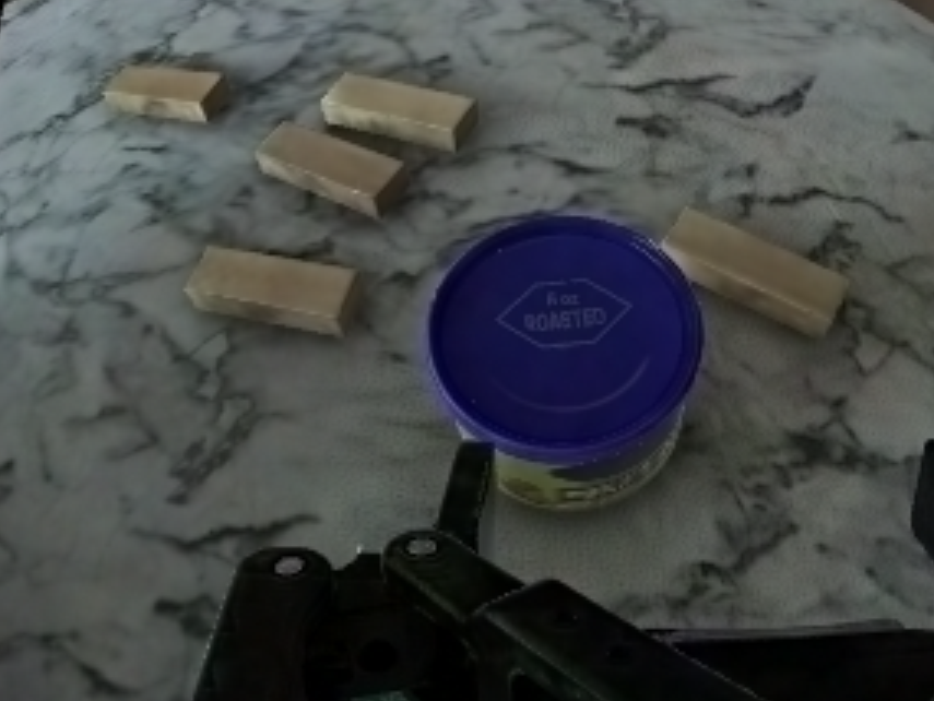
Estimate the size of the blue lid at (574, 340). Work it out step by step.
Actual size ≈ 8.6 cm
Opposite edges: (423, 340), (704, 340)
Size in pixels = 704 − 423 = 281 px
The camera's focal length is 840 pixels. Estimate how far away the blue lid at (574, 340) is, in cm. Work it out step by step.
Depth = focal length × actual size ÷ size in pixels = 840 × 8.6 ÷ 281 = 25.7 cm
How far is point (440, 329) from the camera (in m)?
0.258
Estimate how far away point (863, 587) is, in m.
0.281
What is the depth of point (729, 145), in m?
0.387
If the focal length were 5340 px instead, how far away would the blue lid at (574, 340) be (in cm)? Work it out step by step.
Depth = focal length × actual size ÷ size in pixels = 5340 × 8.6 ÷ 281 = 163.4 cm
